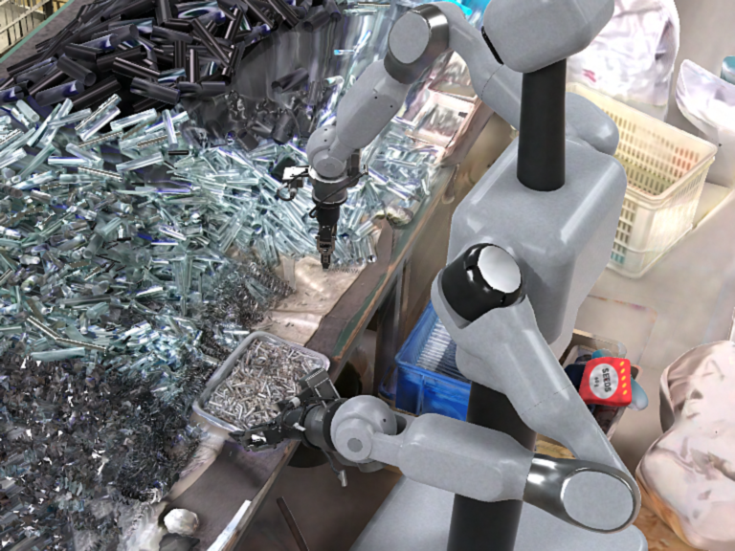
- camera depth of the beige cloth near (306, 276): 2.70 m
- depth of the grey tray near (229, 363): 2.45 m
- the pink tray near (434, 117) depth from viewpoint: 3.14 m
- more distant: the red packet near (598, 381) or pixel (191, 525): the red packet near (598, 381)
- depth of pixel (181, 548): 2.12 m
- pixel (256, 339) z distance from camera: 2.51 m
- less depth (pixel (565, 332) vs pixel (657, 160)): pixel (565, 332)
